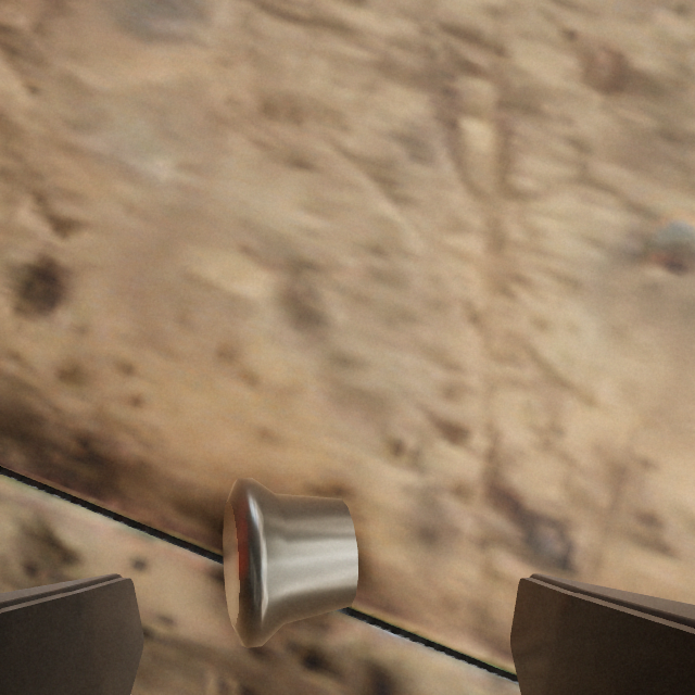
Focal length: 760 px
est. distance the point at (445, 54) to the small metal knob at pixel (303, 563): 89 millimetres
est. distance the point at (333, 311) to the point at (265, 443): 23 millimetres
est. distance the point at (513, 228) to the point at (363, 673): 71 millimetres
